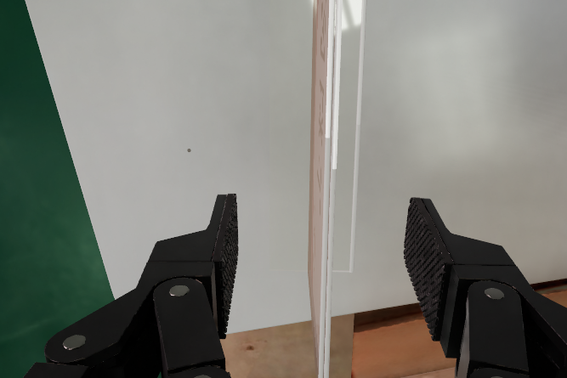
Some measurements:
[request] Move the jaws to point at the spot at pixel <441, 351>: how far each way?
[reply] Slide 0.105 m right and 0.212 m down.
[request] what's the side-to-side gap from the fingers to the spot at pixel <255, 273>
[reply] It's 0.036 m left.
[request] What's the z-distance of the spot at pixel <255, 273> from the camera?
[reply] Around 0.497 m.
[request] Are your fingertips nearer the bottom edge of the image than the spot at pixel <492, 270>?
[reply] No.
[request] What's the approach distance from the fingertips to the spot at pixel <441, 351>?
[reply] Roughly 0.195 m ahead of the tips.
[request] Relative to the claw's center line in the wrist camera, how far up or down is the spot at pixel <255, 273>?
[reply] A correction of 0.194 m down.
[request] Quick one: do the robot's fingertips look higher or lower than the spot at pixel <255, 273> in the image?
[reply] The robot's fingertips are higher in the image.
